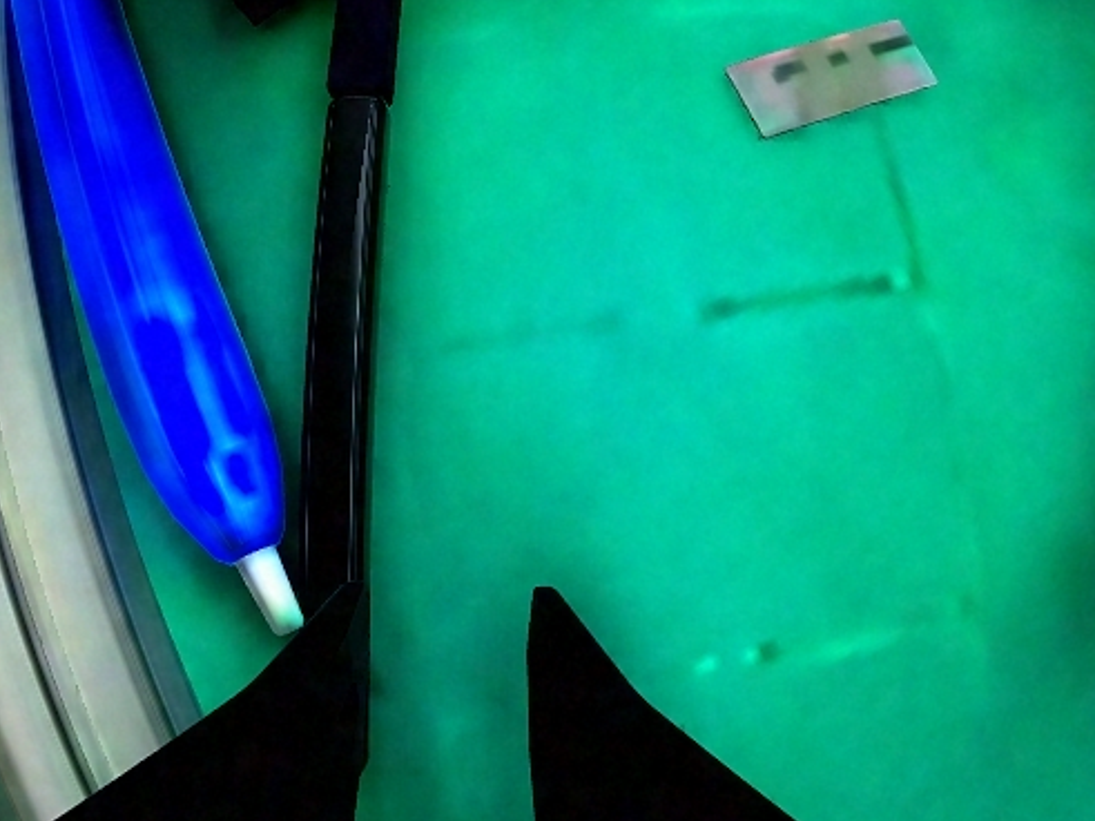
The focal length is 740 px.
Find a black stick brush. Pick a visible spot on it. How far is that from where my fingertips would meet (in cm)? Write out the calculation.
Where the fingertips would meet: pixel (449, 615), depth ≈ 10.6 cm
Black stick brush: pixel (340, 516), depth ≈ 12.8 cm
Forward = object depth − fingertip depth = 12.8 − 10.6 = 2.2 cm
Right of the fingertips ≈ -2.0 cm
Down from the fingertips ≈ -1.1 cm
Total distance = √(forward² + right² + down²) = √(2.2² + (-2.0)² + (-1.1)²) = 3.2 cm
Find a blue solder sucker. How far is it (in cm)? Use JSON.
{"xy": [224, 503], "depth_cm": 11.5}
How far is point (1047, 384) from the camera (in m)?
0.126
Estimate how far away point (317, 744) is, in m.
0.069
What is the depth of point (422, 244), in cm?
14.2
